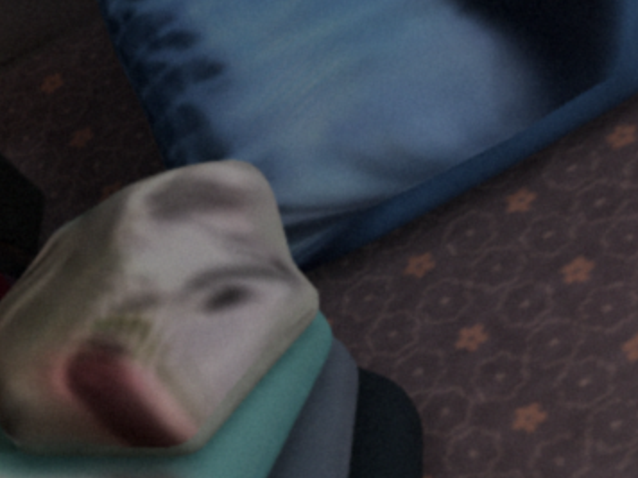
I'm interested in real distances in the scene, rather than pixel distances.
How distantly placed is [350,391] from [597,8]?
383 mm

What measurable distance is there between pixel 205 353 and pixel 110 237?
0.529 feet

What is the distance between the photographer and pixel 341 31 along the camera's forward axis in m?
1.603

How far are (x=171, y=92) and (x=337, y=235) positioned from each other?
0.603ft

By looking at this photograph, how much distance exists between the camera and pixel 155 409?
4.205ft

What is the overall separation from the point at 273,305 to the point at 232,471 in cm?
11.7

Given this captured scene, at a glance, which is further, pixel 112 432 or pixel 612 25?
pixel 612 25

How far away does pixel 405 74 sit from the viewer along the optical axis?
1.576 m

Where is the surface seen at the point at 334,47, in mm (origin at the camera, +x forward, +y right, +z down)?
(1598, 12, -154)

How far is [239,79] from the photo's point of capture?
161.1 centimetres

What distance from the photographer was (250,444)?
131.8 centimetres

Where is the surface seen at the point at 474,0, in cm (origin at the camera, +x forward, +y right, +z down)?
(158.8, 12.4, -19.0)

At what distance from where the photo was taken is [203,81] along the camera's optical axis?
5.329 feet

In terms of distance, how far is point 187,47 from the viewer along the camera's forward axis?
5.396 feet

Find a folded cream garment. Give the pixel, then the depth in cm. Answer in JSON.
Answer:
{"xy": [133, 265], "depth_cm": 139.6}

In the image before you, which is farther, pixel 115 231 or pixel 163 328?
pixel 115 231

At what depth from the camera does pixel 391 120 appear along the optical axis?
157.1cm

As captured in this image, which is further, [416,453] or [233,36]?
[233,36]
